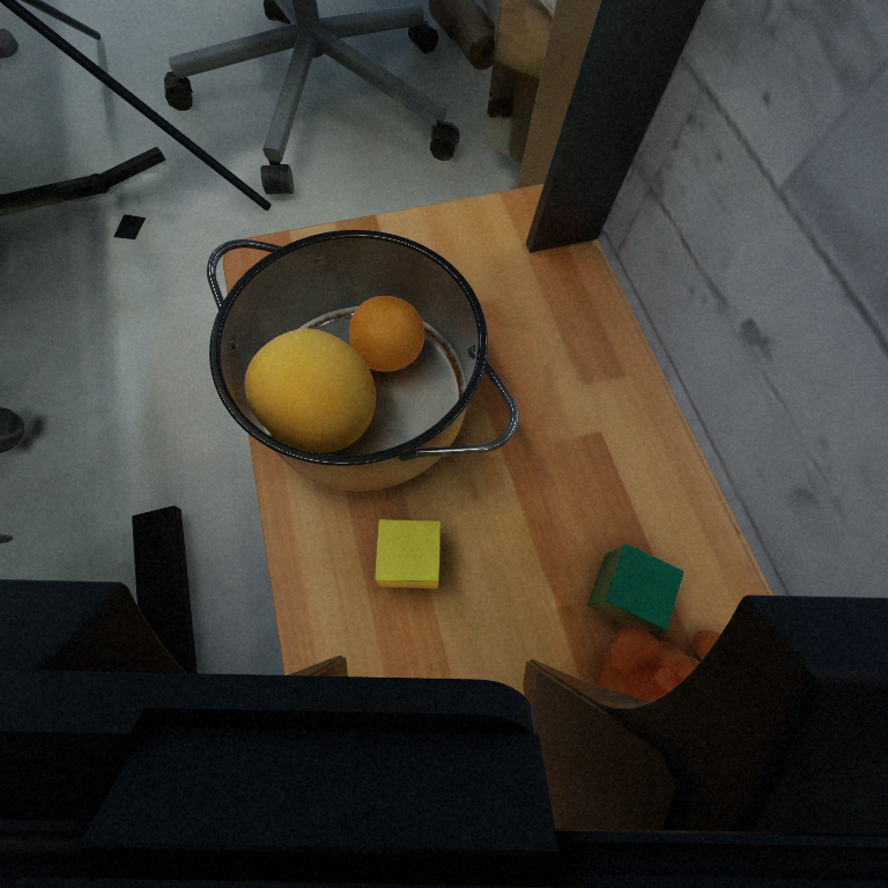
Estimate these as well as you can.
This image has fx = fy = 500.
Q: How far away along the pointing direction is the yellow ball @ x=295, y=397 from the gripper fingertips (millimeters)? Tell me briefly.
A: I'd say 106 mm.
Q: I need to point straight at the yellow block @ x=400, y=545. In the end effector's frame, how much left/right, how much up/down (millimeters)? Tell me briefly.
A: Move the gripper 18 mm left and 16 mm down.
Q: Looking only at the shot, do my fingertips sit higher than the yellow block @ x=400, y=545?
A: No.
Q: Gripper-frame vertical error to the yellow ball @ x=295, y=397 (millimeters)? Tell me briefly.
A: You need 49 mm up.
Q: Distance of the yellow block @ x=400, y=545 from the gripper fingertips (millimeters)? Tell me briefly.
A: About 86 mm straight-line.
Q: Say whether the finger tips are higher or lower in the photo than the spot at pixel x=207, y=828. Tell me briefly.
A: The finger tips are higher in the photo.
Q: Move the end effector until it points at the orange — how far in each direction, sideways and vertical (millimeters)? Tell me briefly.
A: Translate 28 mm left and 57 mm up.
